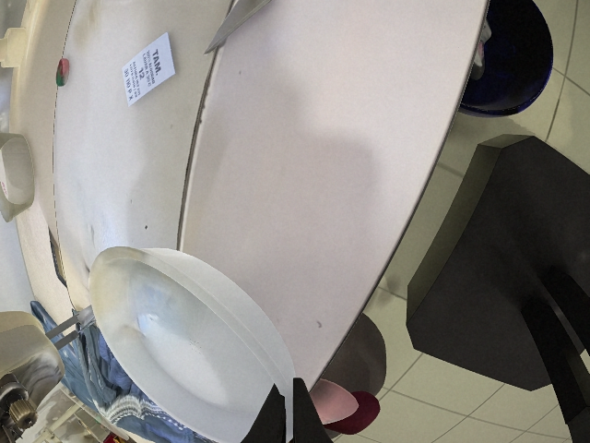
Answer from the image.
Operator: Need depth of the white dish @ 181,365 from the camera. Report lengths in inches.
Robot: 4.9 inches
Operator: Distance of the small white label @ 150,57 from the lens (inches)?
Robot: 4.8 inches
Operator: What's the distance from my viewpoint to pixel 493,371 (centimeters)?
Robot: 60.0 centimeters
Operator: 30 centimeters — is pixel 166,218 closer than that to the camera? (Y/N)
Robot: Y
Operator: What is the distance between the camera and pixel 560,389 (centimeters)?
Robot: 28.2 centimeters
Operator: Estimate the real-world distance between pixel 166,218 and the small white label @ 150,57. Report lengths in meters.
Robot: 0.091 meters
